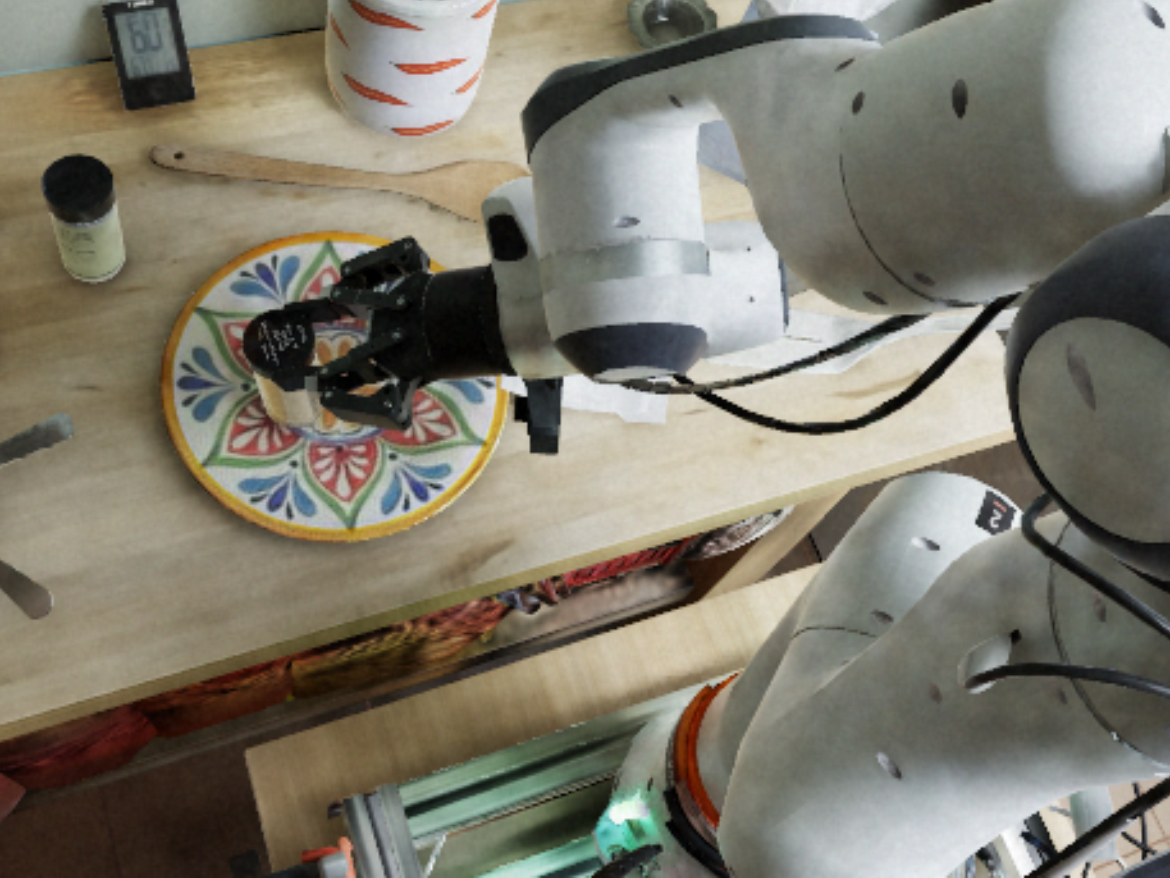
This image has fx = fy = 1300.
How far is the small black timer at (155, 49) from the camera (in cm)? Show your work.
True size ≈ 6.0 cm
Endpoints: (113, 58), (186, 43)
Size in the image = √((186 - 113)² + (58 - 43)²) = 75 px
Depth = focal length · true size / size in the image = 1300 · 6.0 / 75 = 104.0 cm
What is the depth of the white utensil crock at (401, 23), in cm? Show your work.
True size ≈ 13.5 cm
Endpoints: (328, 23), (491, 23)
Size in the image = 491 - 328 = 163 px
Depth = focal length · true size / size in the image = 1300 · 13.5 / 163 = 107.7 cm
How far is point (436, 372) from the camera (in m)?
0.859
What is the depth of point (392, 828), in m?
0.906
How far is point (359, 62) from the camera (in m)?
1.072
